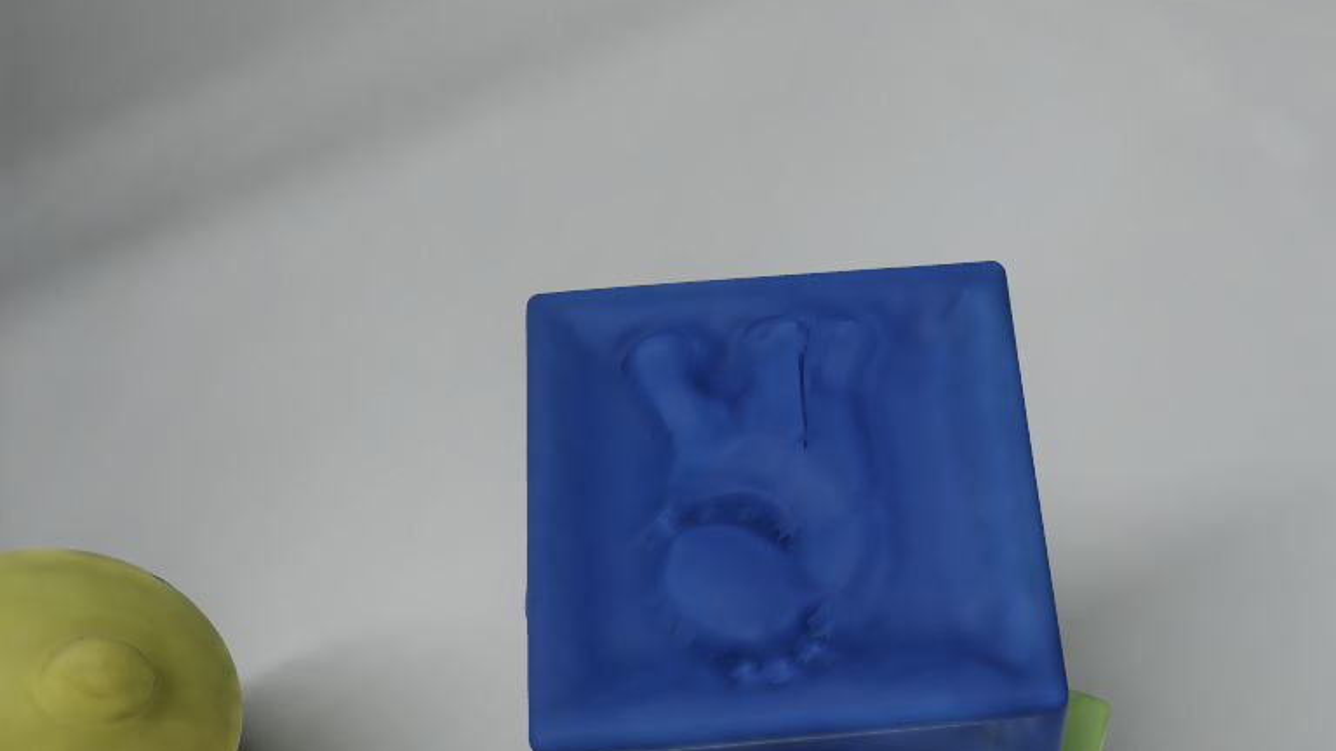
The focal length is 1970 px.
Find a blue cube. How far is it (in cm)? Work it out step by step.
Position in the image: (797, 586)
Opposite edges: (525, 597), (1047, 554)
Apparent size = sqrt((1047 - 525)**2 + (597 - 554)**2) = 524 px
Physical size ~ 5.3 cm
Depth = focal length * physical size / apparent size = 1970 * 5.3 / 524 = 19.9 cm
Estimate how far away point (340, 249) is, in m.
0.349
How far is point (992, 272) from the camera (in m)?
0.217
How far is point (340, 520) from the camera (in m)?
0.324
